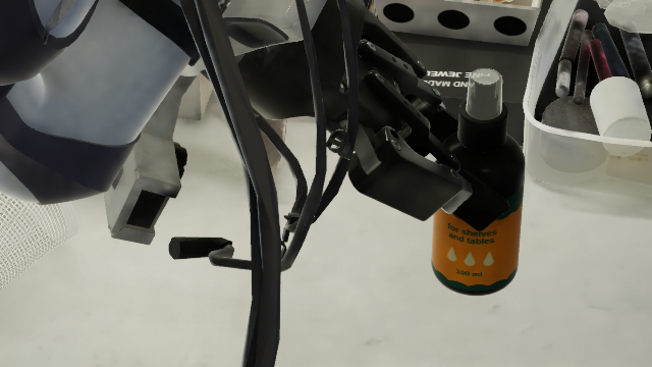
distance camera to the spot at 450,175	1.2 metres.
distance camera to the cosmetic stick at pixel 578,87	1.6 metres.
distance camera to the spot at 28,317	1.5 metres.
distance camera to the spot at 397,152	1.2 metres.
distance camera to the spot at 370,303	1.5 metres.
